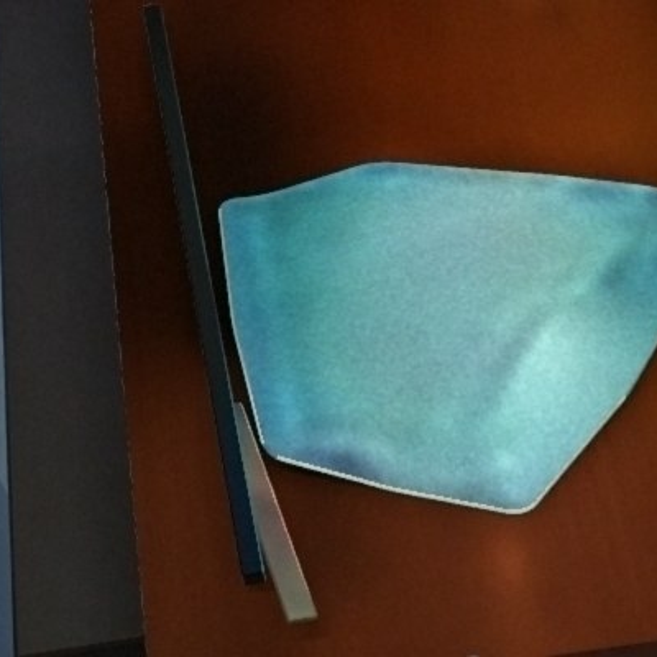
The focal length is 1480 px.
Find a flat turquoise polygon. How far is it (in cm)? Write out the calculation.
Location: (519, 326)
Endpoints: (230, 309), (650, 357)
Size in the image = sqrt((650 - 230)^2 + (357 - 309)^2) = 423 px
Physical size ≈ 12.3 cm
Depth = focal length * physical size / size in the image = 1480 * 12.3 / 423 = 43.0 cm
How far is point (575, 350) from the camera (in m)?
0.430
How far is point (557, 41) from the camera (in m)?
0.498
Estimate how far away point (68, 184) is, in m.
0.485
